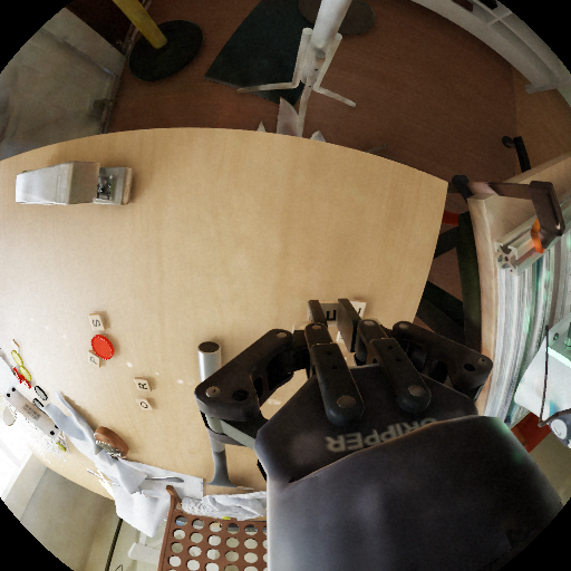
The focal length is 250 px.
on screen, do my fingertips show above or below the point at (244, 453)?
above

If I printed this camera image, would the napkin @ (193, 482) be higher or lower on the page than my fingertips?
lower

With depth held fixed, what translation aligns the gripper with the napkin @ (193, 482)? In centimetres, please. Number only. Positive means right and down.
-19.6, 37.0

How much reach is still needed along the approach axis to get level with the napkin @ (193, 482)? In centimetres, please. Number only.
3.5

